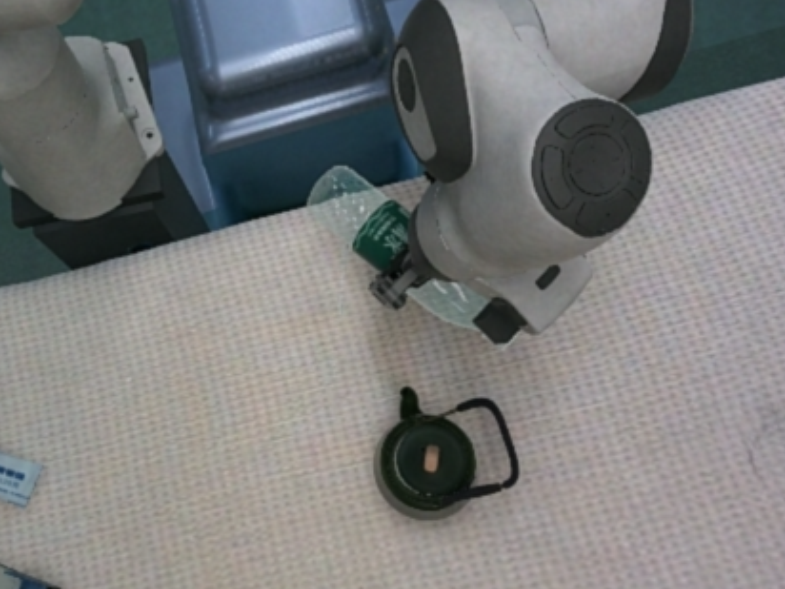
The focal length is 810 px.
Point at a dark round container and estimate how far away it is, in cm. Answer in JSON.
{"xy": [446, 507], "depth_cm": 70.7}
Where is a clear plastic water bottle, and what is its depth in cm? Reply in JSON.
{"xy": [380, 223], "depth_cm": 72.8}
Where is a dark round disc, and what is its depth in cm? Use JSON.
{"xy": [429, 456], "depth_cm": 70.1}
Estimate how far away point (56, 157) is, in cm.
79.1
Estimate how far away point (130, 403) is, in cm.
82.9
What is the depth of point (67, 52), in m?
0.73
